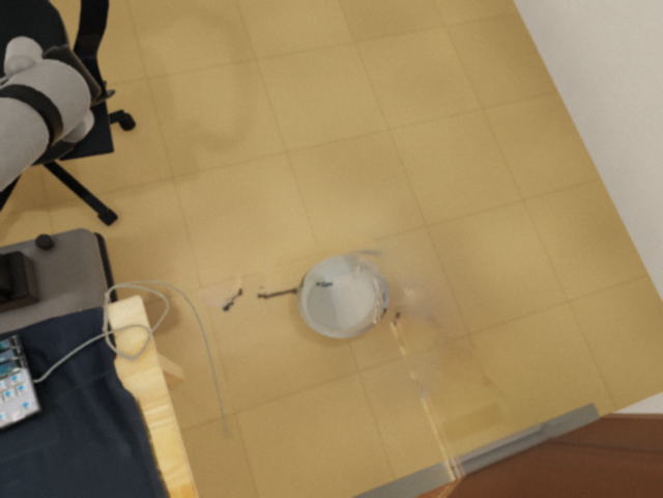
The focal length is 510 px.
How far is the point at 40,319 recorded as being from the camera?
1353 mm

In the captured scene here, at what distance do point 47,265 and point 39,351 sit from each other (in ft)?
2.168

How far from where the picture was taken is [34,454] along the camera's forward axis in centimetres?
78.2

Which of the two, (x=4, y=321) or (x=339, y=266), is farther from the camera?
(x=339, y=266)

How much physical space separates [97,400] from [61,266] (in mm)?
718

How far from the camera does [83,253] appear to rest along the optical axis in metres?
1.421

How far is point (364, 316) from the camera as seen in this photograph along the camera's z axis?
168.2 centimetres

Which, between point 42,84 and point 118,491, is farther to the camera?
point 118,491

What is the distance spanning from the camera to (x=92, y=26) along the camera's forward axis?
44.17 inches

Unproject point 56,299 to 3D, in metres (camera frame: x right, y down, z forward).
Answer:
(-0.738, 0.135, 1.373)

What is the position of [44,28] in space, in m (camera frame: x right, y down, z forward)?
(-0.729, -0.558, 1.297)

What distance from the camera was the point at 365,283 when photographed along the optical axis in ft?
5.632

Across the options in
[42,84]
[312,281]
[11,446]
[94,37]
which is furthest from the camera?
[312,281]

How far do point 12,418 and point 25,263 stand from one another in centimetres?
67.8

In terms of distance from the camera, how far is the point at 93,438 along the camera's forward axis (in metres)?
0.801

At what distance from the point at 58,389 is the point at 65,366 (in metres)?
0.036

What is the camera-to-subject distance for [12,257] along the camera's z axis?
4.288 feet
